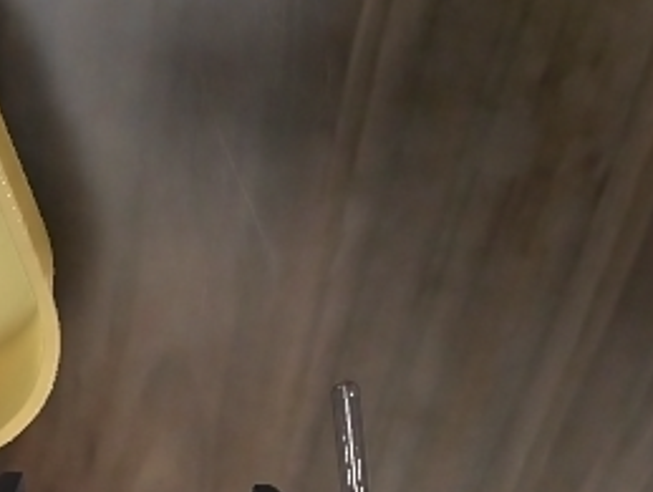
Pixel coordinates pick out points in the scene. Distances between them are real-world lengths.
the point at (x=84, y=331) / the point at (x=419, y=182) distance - 13.3 centimeters
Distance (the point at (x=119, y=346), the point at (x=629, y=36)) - 20.0 centimeters
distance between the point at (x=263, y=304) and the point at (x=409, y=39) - 10.4 centimeters
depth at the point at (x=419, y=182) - 29.5 centimeters
